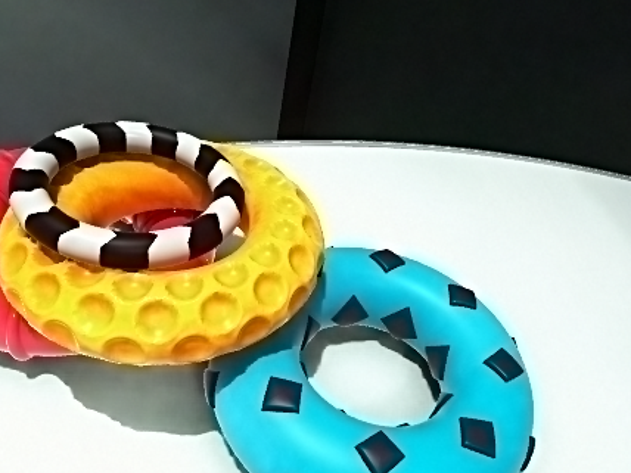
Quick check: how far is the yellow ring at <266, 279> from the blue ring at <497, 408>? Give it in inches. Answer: 2.8 inches
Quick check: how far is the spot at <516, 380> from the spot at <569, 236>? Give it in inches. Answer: 5.4 inches
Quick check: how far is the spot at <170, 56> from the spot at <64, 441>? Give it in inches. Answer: 53.8 inches
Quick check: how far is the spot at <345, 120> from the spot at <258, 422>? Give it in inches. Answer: 58.1 inches
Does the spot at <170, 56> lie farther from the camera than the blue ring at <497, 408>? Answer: yes
